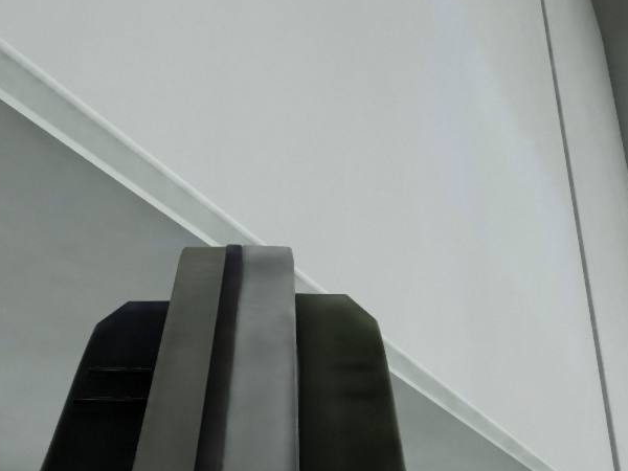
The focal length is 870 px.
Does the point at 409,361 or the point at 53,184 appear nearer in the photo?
the point at 53,184

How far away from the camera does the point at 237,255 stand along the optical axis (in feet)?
0.253

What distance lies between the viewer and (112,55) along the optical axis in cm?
10.9

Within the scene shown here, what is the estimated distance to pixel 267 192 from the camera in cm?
14.3

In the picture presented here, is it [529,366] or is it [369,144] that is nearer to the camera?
[369,144]

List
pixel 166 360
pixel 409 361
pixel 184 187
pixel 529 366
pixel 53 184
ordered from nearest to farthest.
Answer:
1. pixel 166 360
2. pixel 184 187
3. pixel 53 184
4. pixel 409 361
5. pixel 529 366

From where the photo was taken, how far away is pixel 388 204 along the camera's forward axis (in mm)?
201

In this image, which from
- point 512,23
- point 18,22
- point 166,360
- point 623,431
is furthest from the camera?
point 623,431

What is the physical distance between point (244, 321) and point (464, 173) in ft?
0.723

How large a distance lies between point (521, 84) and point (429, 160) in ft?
0.703

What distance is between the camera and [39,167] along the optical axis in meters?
0.156

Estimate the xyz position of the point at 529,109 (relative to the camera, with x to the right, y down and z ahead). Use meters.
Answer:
(0.109, -0.064, 0.443)

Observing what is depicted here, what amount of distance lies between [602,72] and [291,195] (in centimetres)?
102.3

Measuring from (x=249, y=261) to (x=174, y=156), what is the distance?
0.046m

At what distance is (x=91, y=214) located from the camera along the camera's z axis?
6.81 inches

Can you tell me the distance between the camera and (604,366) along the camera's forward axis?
494mm

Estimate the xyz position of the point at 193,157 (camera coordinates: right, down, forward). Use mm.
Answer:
(-17, -11, 123)

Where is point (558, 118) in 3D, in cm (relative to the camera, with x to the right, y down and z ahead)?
(15.5, -7.4, 55.6)

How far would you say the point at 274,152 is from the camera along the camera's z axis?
0.487 ft

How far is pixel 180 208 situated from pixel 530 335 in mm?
229

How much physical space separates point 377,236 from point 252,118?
0.181ft

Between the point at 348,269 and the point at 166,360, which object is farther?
the point at 348,269

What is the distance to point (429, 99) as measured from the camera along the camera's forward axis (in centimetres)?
25.6
